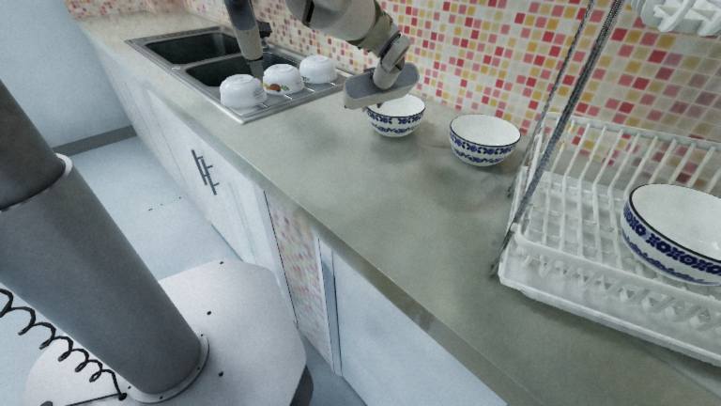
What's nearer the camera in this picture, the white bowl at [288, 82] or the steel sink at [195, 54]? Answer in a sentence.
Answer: I'd say the white bowl.
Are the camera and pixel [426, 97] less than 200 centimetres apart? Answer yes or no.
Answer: Yes
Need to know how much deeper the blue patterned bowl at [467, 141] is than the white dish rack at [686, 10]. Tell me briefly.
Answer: Roughly 43.7 centimetres farther from the camera.
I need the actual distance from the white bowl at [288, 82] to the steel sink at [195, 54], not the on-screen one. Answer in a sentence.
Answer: They're about 97.9 centimetres apart.
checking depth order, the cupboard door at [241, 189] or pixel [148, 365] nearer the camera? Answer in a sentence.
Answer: The nearer one is pixel [148, 365].
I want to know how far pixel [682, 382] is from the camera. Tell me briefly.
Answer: Maybe 36.4 centimetres.
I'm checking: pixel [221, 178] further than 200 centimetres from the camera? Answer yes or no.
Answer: No
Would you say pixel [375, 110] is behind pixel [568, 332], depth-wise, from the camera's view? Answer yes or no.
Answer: Yes
